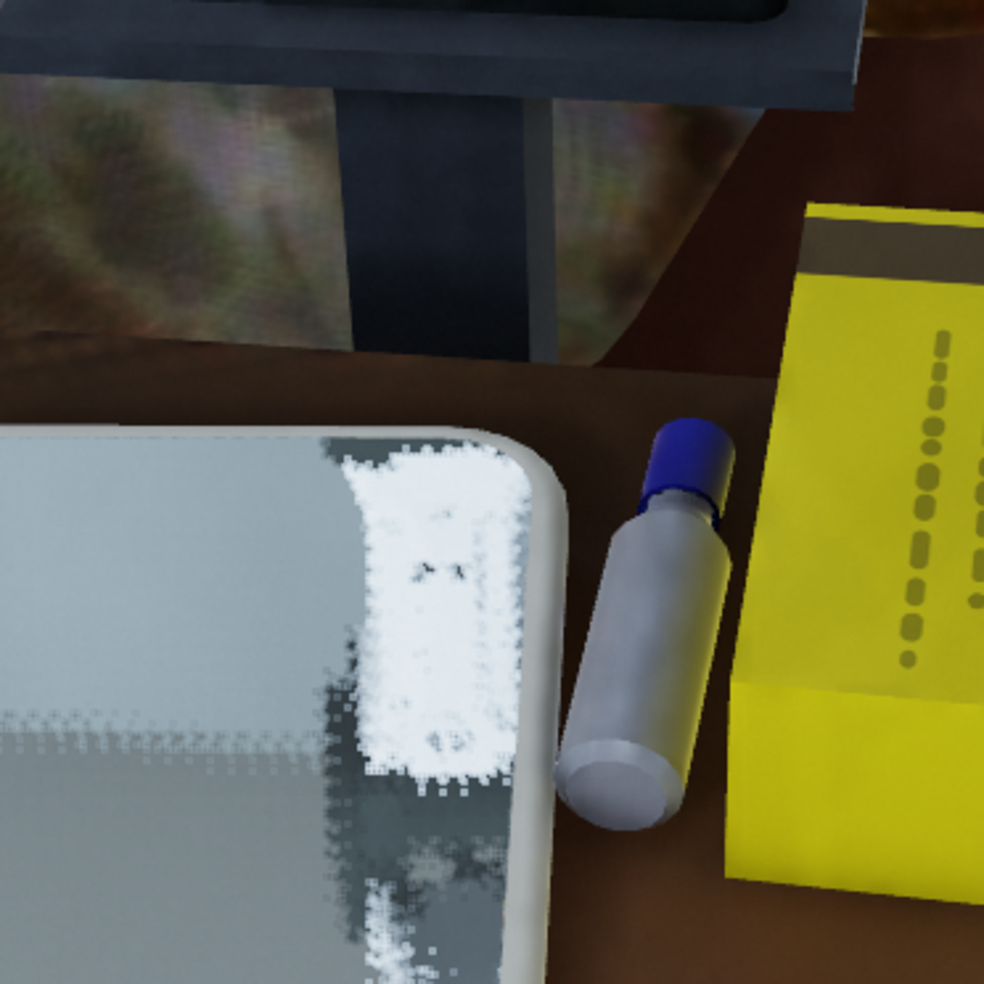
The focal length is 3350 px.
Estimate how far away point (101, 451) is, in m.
0.745
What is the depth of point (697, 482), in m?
0.712
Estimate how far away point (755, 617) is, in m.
0.633
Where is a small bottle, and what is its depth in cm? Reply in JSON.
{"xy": [630, 673], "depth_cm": 66.6}
